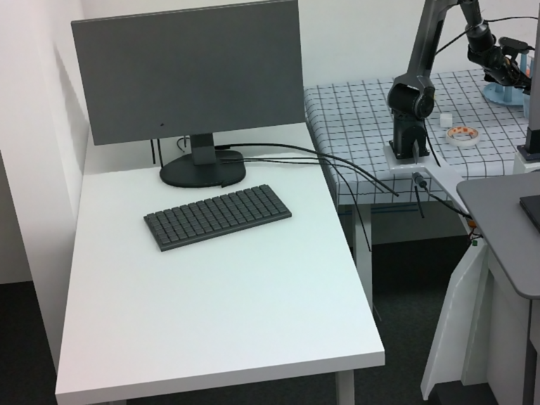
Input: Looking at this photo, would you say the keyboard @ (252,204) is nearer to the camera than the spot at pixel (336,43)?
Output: yep
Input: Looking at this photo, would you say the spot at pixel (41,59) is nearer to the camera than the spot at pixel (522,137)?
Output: yep
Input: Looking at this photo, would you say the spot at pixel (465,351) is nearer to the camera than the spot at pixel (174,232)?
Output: nope
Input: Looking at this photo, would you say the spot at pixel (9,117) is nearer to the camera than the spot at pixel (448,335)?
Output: yep
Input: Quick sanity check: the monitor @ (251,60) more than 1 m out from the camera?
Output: yep
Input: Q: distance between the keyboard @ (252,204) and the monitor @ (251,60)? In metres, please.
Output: 0.32 m
